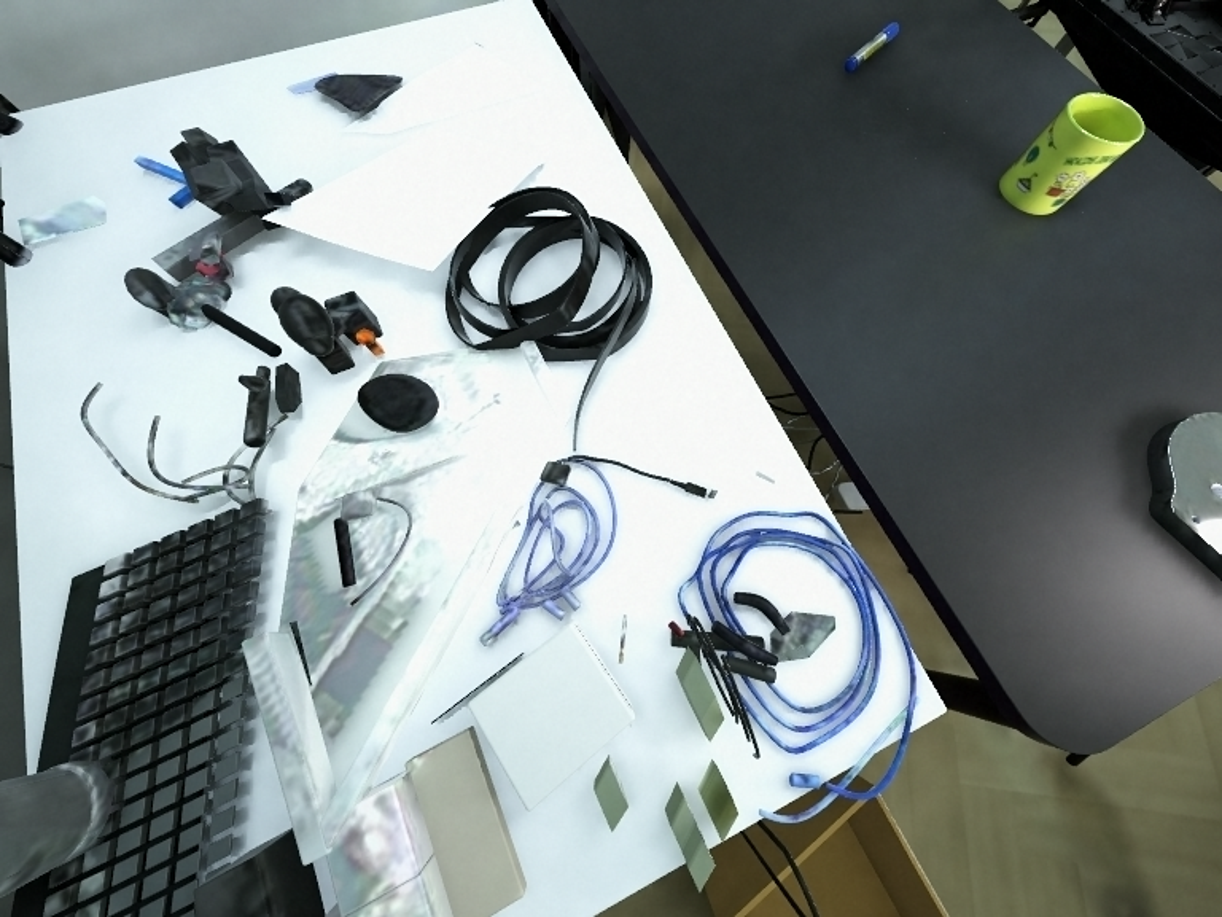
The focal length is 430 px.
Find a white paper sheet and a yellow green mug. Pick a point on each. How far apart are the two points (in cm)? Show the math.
White paper sheet: at (403, 215), depth ≈ 54.7 cm
Yellow green mug: at (1087, 153), depth ≈ 50.3 cm
Offset across the image ≈ 81.7 cm
Depth offset = 54.7 - 50.3 = 4.4 cm
Straight-line distance = √(offset across the image² + depth offset²) = √(81.7² + 4.4²) = 81.8 cm
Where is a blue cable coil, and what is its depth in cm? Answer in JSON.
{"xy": [770, 532], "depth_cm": 45.3}
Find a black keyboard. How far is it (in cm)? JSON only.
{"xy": [121, 709], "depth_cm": 37.8}
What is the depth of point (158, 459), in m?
0.48
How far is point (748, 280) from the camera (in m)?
0.54
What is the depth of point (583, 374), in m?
0.52
